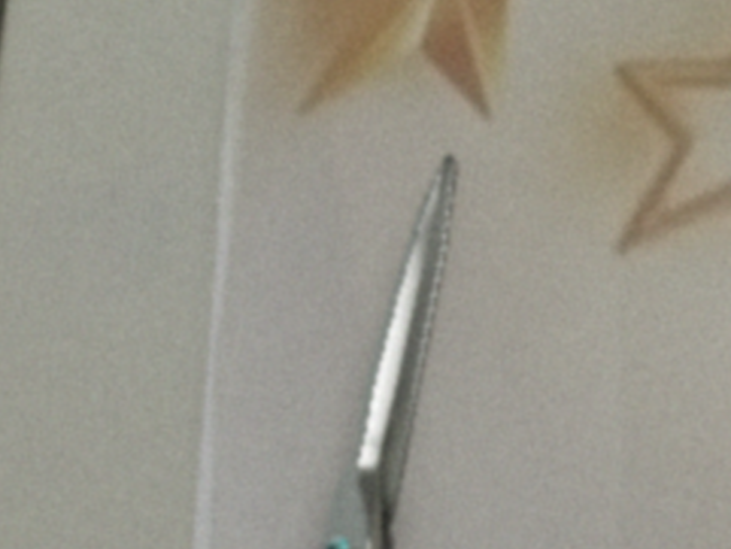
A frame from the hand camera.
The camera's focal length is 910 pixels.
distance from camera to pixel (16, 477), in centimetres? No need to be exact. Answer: It's 35 cm away.
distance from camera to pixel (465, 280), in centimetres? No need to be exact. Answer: It's 25 cm away.
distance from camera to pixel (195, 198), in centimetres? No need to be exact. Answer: It's 33 cm away.
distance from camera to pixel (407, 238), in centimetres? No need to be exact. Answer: It's 27 cm away.
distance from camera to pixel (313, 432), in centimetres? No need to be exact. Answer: It's 27 cm away.
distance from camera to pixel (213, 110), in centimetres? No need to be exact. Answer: It's 34 cm away.
